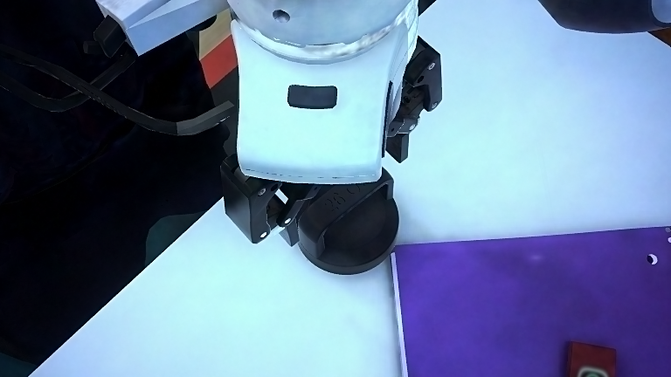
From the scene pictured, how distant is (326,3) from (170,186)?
0.48 meters

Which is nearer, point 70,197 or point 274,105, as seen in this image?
point 274,105

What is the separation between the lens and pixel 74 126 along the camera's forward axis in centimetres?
64.9

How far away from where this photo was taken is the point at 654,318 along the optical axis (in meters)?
0.58

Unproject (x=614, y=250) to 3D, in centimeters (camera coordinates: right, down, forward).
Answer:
(19.7, 4.4, 60.1)

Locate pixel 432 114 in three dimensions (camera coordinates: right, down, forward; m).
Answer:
(0.076, -0.058, 0.667)

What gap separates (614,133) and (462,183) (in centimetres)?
12.8

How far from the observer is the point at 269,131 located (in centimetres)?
36.1

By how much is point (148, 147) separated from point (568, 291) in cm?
38.2

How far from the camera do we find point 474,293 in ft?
1.93

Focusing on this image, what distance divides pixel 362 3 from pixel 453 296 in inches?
11.60

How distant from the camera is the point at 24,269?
0.76m

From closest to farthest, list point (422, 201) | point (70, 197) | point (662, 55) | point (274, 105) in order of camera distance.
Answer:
1. point (274, 105)
2. point (422, 201)
3. point (662, 55)
4. point (70, 197)

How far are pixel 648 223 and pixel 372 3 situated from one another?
1.200ft

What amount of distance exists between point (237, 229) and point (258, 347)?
9.1 centimetres

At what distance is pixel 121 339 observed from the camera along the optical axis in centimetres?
58.6

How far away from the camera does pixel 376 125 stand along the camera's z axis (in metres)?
0.36

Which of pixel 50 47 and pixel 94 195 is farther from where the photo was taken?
pixel 94 195

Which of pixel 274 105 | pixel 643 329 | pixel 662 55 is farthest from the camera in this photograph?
pixel 662 55

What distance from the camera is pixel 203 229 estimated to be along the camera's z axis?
623 millimetres

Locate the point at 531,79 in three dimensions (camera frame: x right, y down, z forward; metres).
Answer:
(0.157, -0.087, 0.681)

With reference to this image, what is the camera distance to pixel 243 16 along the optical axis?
1.183ft

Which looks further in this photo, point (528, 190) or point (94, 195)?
point (94, 195)
